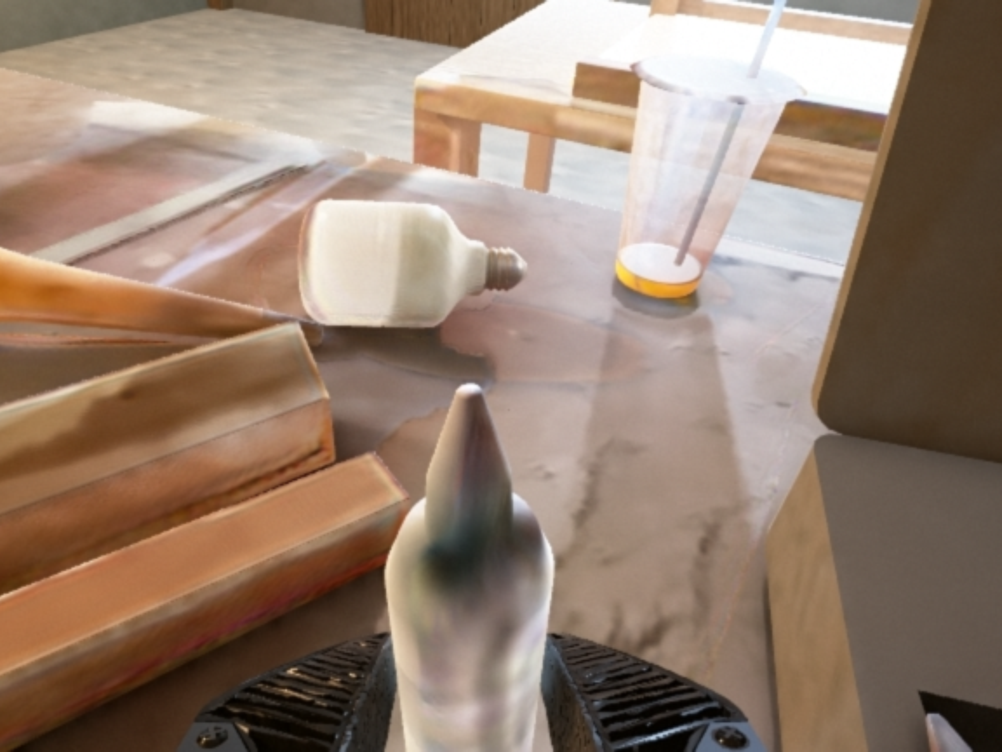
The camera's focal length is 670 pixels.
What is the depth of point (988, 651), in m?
0.193
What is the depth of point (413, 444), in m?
0.340
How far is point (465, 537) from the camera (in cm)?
11.2
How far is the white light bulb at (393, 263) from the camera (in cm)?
39.1
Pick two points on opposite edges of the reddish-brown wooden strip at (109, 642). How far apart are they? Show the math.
Physical size ≈ 4.8 cm
Edges: (79, 565), (128, 690)
Apparent size = √((128 - 79)² + (690 - 565)²) = 134 px
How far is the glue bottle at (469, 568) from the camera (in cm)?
12.5
